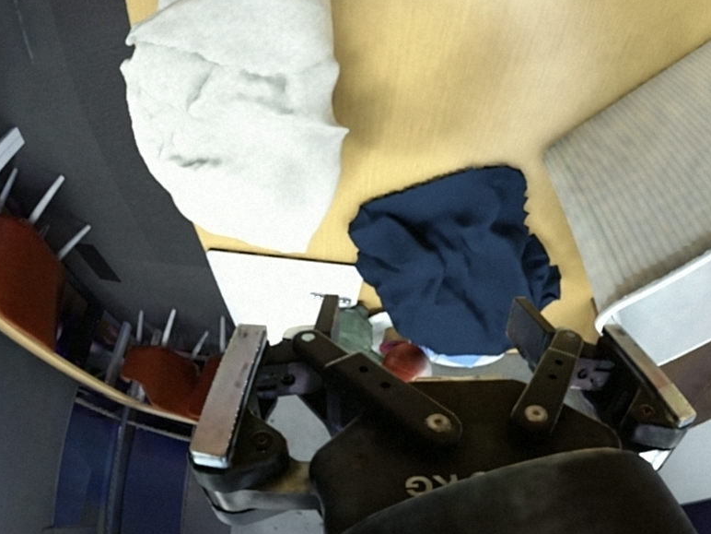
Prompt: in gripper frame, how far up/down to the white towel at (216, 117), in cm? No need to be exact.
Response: 10 cm up.

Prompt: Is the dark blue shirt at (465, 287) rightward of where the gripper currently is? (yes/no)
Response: Yes.

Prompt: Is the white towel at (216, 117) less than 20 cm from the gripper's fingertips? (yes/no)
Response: Yes.

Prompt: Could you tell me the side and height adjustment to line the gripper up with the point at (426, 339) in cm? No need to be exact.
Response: 5 cm right, then 15 cm down.

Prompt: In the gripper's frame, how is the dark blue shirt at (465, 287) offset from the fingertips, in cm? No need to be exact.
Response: 8 cm right, then 7 cm down, then 18 cm forward.

